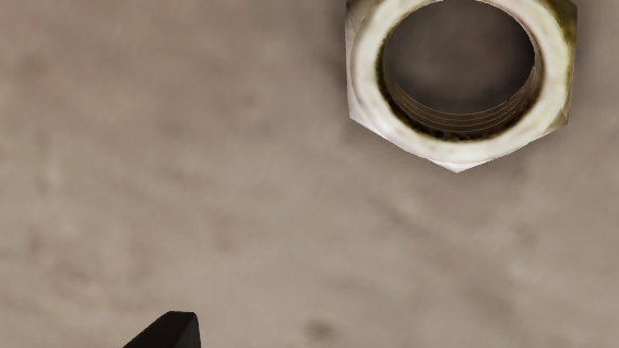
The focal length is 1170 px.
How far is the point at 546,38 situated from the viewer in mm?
174

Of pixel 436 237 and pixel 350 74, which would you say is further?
pixel 436 237

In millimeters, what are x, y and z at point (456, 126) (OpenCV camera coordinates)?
(24, -8, 189)

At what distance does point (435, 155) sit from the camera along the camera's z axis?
0.19 meters

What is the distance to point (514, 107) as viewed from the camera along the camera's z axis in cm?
18.5

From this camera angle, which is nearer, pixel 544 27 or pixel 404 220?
pixel 544 27

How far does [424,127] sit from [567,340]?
5.9cm

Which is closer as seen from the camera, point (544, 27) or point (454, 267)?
point (544, 27)

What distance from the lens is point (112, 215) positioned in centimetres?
21.6

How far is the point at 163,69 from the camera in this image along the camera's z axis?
7.76 inches

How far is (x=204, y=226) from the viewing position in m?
0.21

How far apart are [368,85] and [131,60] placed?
42 millimetres

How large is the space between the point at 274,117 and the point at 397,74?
0.02 m

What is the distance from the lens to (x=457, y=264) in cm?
21.3

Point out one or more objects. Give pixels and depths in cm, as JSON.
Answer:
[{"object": "large ring nut", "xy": [409, 123], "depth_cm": 18.6}]

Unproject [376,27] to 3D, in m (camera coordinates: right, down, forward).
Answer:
(0.010, -0.022, 0.177)

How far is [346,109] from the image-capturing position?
0.646 feet
